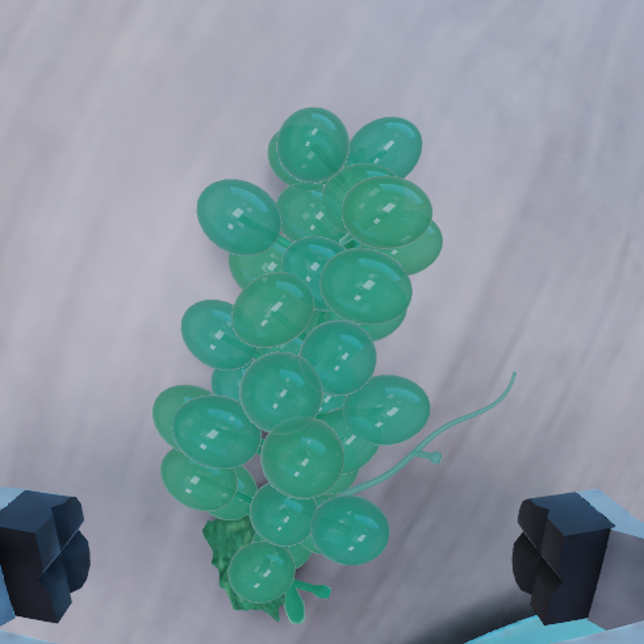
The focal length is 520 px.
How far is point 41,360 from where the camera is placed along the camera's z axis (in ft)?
0.504

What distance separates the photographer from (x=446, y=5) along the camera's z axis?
14.5 cm

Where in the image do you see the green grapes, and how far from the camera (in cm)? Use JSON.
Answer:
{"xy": [358, 199], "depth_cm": 10.6}

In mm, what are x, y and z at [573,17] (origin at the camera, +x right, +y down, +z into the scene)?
(88, -106, 146)

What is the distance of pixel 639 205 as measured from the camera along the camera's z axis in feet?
0.507

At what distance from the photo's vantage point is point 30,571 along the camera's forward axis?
6.6 cm

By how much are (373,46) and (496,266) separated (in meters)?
0.079

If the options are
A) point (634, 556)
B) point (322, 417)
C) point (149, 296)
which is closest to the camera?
point (634, 556)

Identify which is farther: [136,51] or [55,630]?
[55,630]

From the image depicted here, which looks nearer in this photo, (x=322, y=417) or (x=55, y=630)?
(x=322, y=417)

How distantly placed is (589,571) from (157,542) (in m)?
0.141

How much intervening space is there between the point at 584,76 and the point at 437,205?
0.073 m

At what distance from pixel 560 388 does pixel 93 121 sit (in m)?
0.175

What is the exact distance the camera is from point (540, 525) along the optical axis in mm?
77

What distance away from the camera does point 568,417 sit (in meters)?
0.162

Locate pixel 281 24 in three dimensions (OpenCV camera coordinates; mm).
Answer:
(-13, -93, 144)

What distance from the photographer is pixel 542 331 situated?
15.8cm

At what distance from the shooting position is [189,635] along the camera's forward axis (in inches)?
6.58
